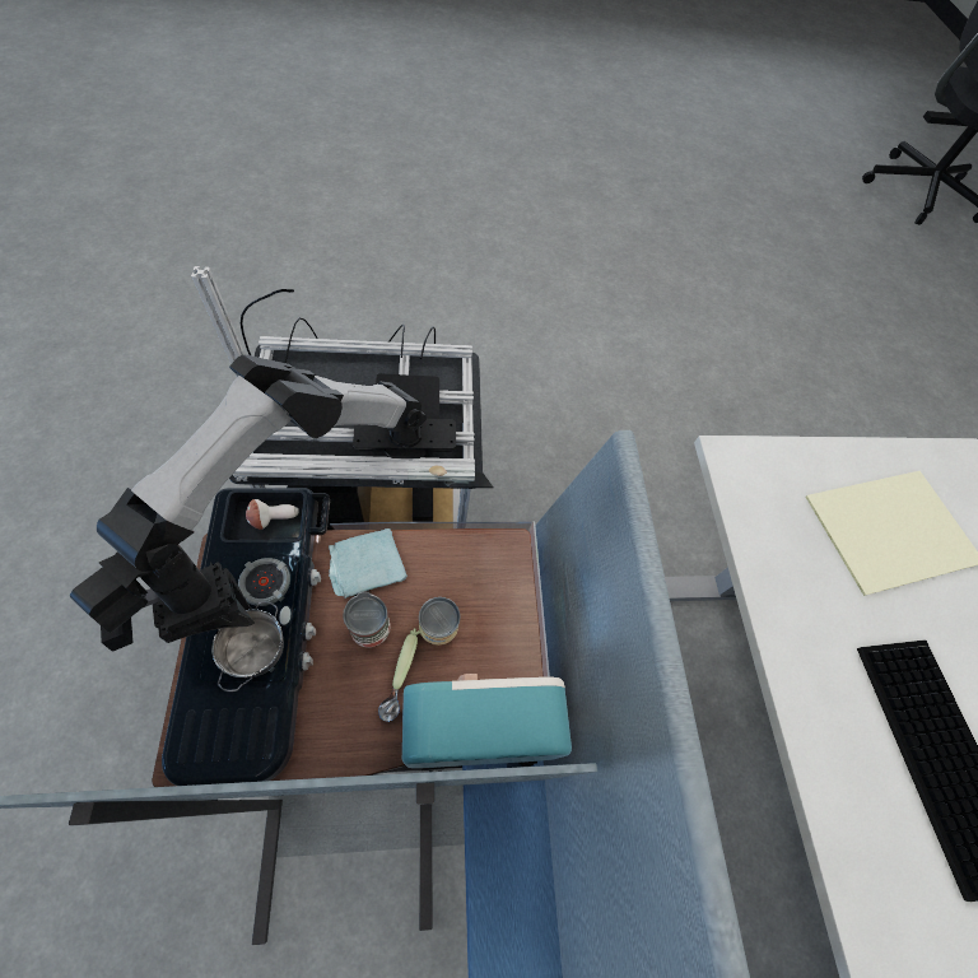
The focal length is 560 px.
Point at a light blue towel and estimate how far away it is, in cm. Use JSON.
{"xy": [348, 559], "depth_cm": 98.3}
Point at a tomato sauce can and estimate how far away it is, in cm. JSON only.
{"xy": [363, 630], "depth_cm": 85.9}
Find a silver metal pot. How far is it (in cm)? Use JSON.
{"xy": [250, 651], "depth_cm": 84.5}
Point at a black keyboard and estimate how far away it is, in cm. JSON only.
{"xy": [942, 727], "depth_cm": 90.0}
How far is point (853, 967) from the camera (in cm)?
75.3
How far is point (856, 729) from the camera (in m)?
0.905
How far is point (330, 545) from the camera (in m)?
0.994
